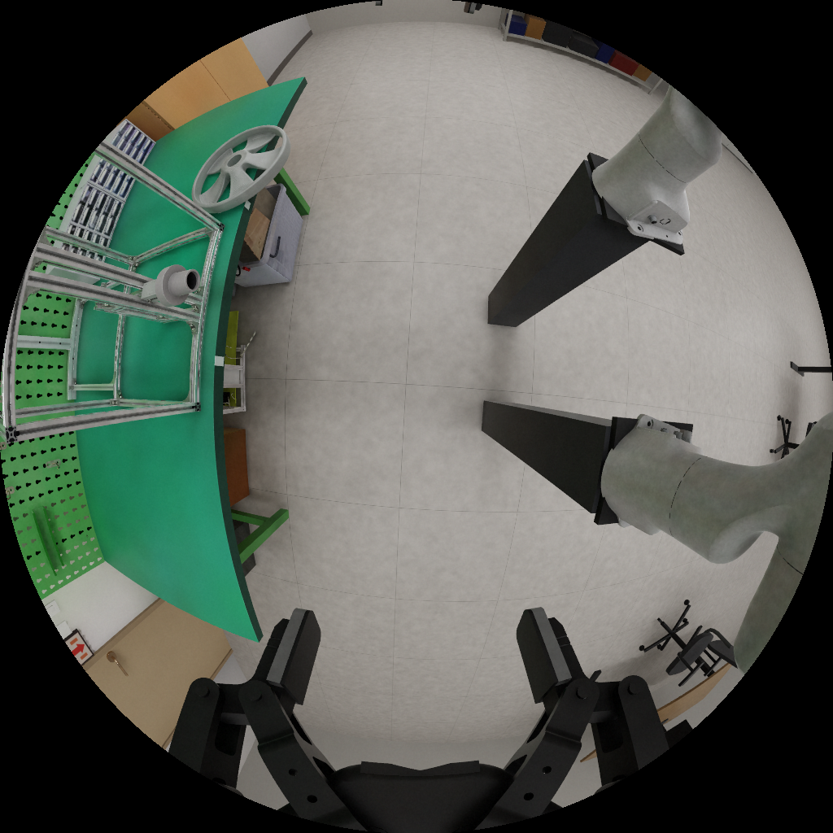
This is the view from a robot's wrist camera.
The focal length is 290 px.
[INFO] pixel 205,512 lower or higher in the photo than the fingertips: Higher
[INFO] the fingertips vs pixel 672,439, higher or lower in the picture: Lower
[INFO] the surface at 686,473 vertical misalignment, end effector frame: Down 11 mm
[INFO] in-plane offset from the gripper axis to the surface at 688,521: Right 289 mm, down 50 mm
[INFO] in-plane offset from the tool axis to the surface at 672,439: Right 337 mm, up 8 mm
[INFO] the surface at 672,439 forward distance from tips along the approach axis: 182 mm
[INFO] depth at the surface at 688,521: 194 mm
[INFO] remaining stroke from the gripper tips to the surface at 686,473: 121 mm
